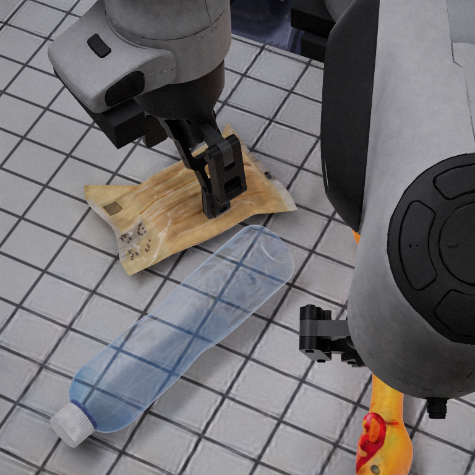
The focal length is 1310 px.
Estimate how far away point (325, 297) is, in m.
1.064
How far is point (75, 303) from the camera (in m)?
1.068
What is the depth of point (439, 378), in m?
0.554
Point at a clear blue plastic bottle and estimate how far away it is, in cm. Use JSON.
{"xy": [210, 299], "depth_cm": 100.1}
